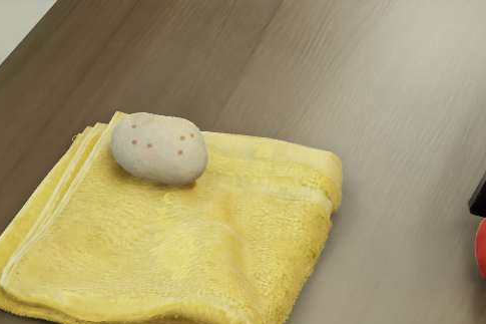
### Set the gripper width for the beige potato: how wide is it? Tell me briefly.
Probably around 0.039 m.

### Work out how far the beige potato is from the camera's viewpoint. Tell me briefly.
The camera is 0.877 m from the beige potato.

### What is the distance between the camera and the yellow towel? Tell me briefly.
About 0.868 m from the camera.

